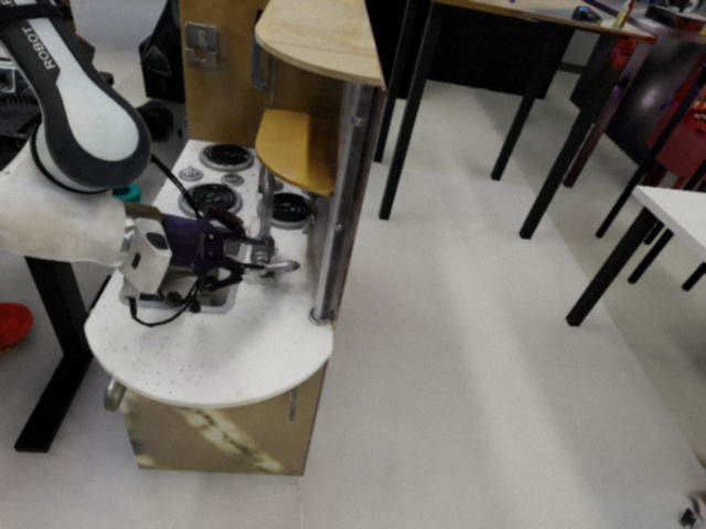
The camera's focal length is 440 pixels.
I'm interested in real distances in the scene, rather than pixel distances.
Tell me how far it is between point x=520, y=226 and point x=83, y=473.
2.02 m
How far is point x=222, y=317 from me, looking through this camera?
0.73 m
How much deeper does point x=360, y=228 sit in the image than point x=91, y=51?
0.49 m
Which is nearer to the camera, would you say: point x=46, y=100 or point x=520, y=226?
point x=46, y=100
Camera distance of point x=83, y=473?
1.04 m
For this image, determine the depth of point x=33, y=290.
1.42 m
